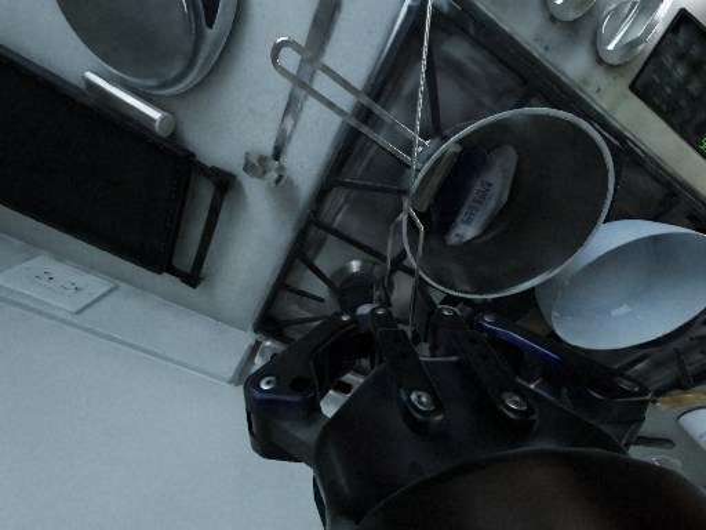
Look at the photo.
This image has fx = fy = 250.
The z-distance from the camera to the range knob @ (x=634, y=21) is 0.24 meters.
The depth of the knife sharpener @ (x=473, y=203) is 0.30 meters.
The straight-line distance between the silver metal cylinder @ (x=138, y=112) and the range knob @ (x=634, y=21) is 0.53 meters.
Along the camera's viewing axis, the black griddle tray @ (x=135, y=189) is 0.36 meters out.
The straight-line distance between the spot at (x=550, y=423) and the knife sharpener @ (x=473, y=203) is 0.27 meters.
